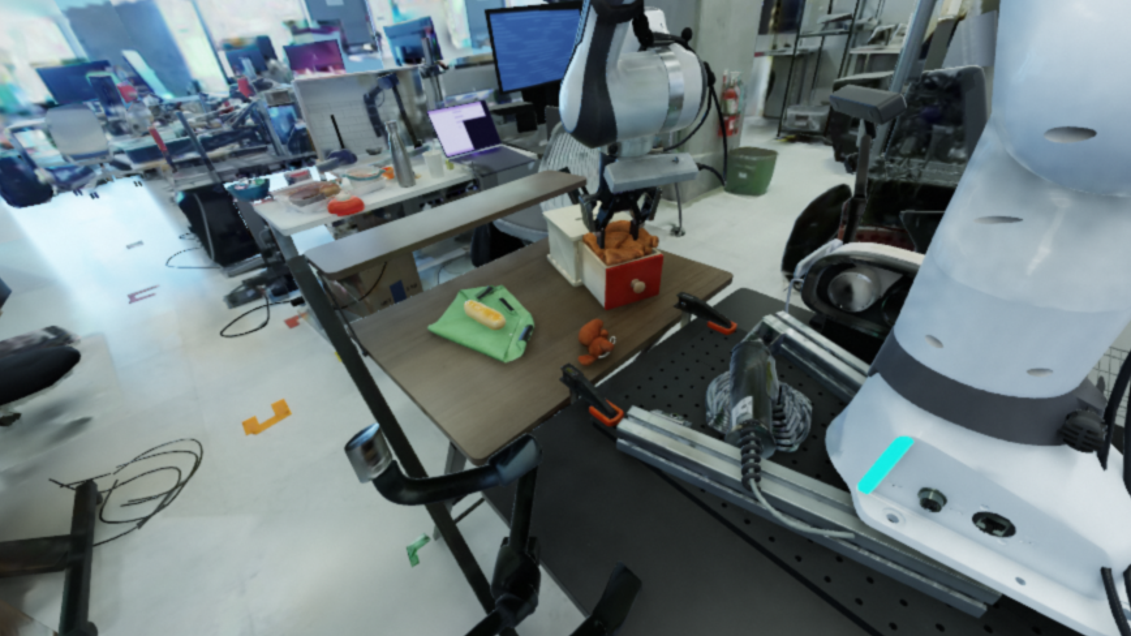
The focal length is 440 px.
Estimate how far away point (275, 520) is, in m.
1.281
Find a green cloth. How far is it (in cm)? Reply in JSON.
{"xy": [474, 339], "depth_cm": 72.9}
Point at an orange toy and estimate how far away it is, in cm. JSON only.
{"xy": [615, 235], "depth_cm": 80.2}
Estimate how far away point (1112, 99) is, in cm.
16.9
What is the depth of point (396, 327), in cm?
80.6
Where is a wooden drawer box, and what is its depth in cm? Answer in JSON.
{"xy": [563, 233], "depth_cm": 84.5}
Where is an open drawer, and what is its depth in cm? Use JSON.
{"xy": [626, 284], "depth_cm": 78.4}
